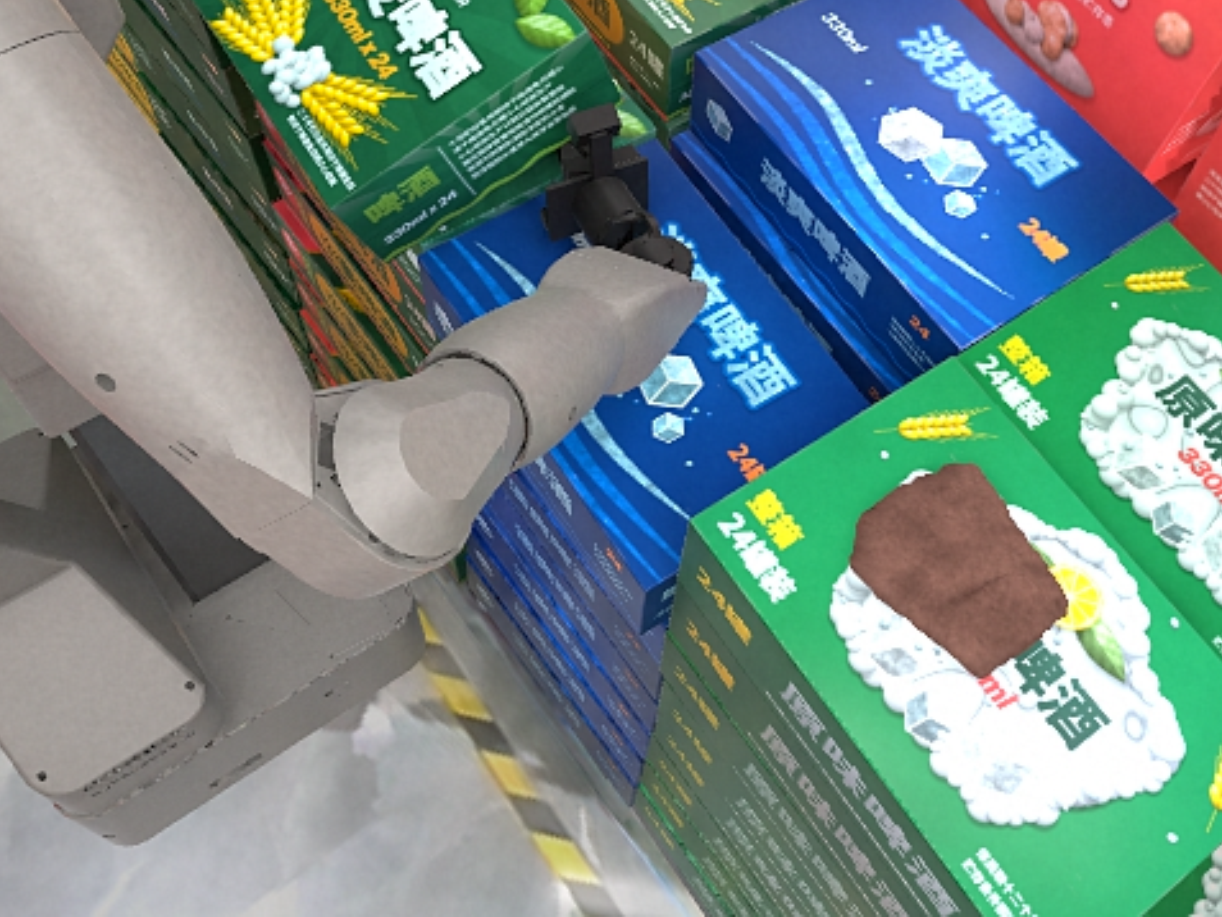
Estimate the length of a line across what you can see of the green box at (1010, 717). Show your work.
True size ≈ 40.6 cm
Endpoints: (784, 460), (1165, 893)
Size in pixels = √((1165 - 784)² + (893 - 460)²) = 577 px
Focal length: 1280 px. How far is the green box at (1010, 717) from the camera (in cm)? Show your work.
Depth = focal length × true size / size in pixels = 1280 × 40.6 / 577 = 90.1 cm
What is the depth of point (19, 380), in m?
1.16
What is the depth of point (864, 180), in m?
1.17
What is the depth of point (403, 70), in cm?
112.4
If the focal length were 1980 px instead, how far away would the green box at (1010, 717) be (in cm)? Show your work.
Depth = focal length × true size / size in pixels = 1980 × 40.6 / 577 = 139.3 cm
